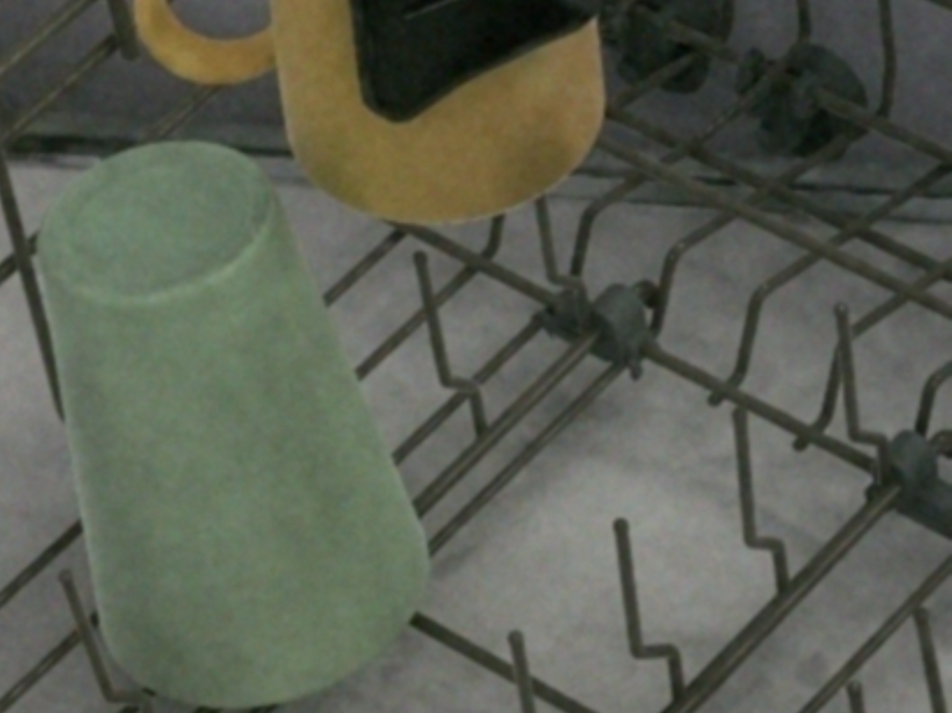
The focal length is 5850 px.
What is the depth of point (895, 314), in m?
1.618
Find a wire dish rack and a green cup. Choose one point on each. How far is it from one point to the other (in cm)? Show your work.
Wire dish rack: pixel (825, 101), depth ≈ 162.9 cm
Green cup: pixel (251, 377), depth ≈ 143.8 cm
Gap across the image ≈ 17.5 cm
Depth gap = 162.9 - 143.8 = 19.1 cm
Total distance = sqrt(gap across the image^2 + depth gap^2) = sqrt(17.5^2 + 19.1^2) = 25.9 cm
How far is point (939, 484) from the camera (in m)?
1.517
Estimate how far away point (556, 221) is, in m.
1.664
